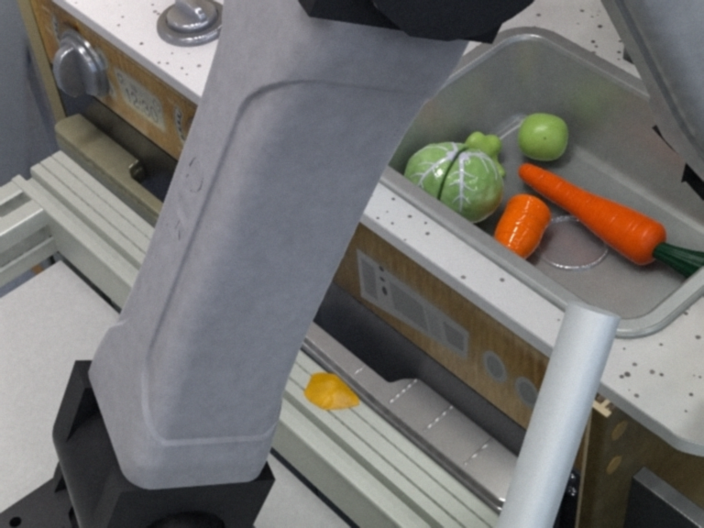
how far is the point at x=65, y=176 from the orange carrot at x=637, y=246 in real life
Report lengths in m. Return JSON.
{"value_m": 0.372}
What's the distance to the point at x=339, y=257 from the camera position in m? Return JSON.
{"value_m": 0.410}
Give the depth of the dial at x=192, y=21 relative to the camera. Report lengths in m. Return JSON.
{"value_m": 0.894}
